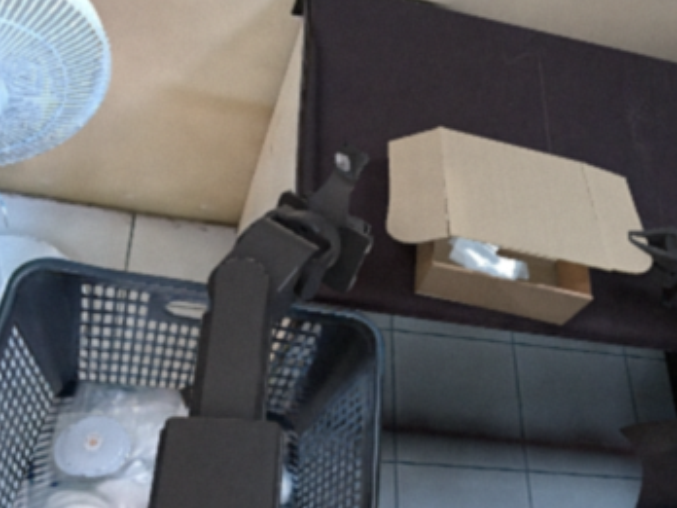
### Tell me how wide the brown cardboard box at (473, 178) is. No need to be exact.
0.22 meters

### Quick question, how long is the brown cardboard box at (473, 178)? No need to be exact.
0.33 meters

### The brown cardboard box at (473, 178) is how far from the camera? No need to be exact.
1.00 meters

